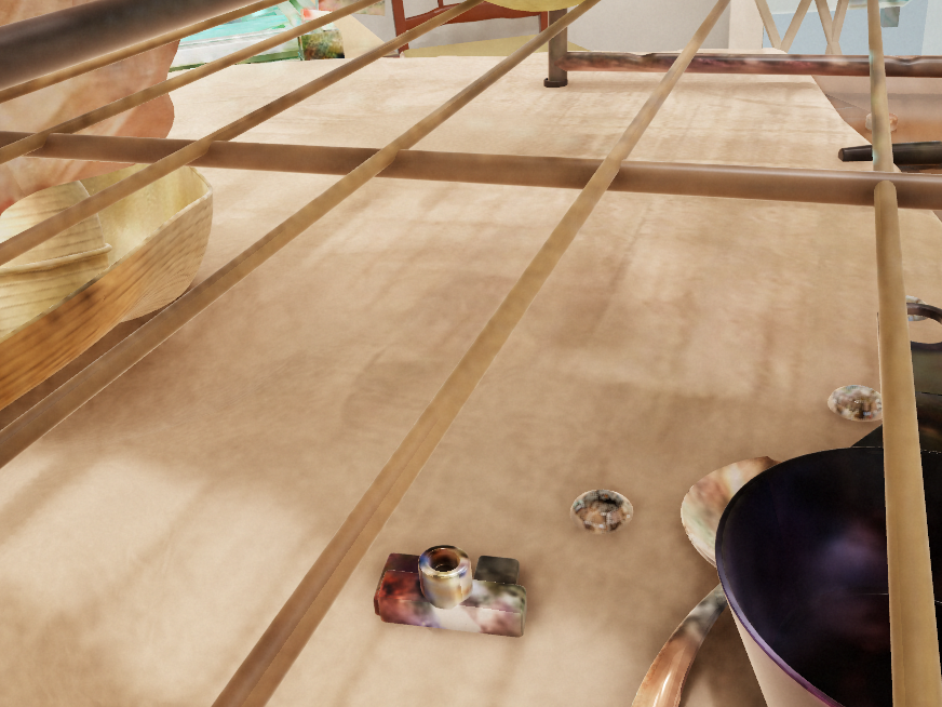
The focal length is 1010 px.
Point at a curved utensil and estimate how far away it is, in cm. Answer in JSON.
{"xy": [659, 680], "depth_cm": 21.8}
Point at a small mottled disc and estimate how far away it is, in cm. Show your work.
Location: (596, 507)
Endpoints: (570, 512), (632, 512)
Span in the image = 632 - 570 = 62 px
Actual span ~ 1.7 cm
Distance = focal length * actual span / span in the image = 1010 * 1.7 / 62 = 27.7 cm
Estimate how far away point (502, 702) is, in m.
0.23
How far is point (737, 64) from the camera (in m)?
0.68
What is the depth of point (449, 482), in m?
0.30
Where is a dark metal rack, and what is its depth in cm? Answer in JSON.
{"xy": [65, 48], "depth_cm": 24.8}
